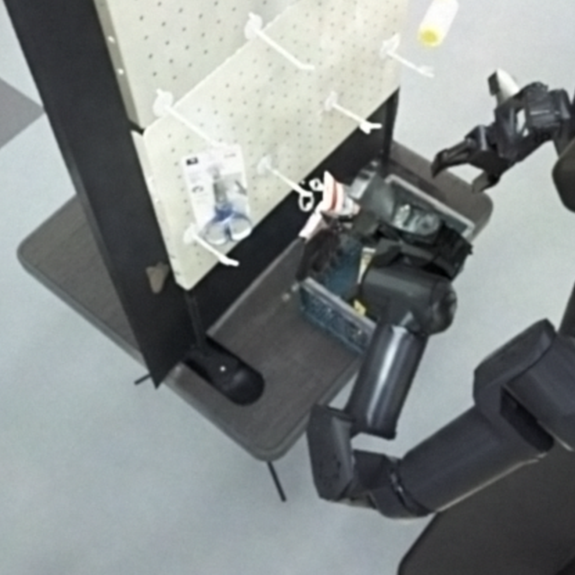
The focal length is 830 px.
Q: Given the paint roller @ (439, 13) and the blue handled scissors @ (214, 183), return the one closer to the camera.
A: The blue handled scissors.
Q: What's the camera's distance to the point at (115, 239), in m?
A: 1.21 metres.
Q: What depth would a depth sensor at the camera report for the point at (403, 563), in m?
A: 1.91 metres.
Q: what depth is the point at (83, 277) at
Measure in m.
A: 1.75 metres.
